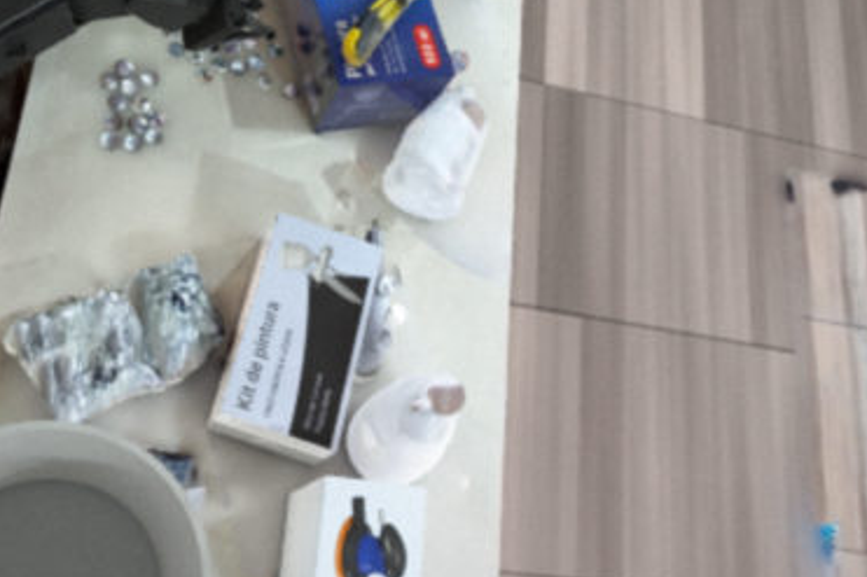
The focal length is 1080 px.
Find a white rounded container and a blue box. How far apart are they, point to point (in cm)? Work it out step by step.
White rounded container: pixel (410, 407), depth: about 102.6 cm
Blue box: pixel (321, 17), depth: about 121.1 cm
Offset across the image: about 41.7 cm
Depth offset = 121.1 - 102.6 = 18.5 cm
Straight-line distance = sqrt(offset across the image^2 + depth offset^2) = sqrt(41.7^2 + 18.5^2) = 45.6 cm
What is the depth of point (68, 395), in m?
1.065
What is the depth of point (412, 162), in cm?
123.2
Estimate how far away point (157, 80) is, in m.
1.258
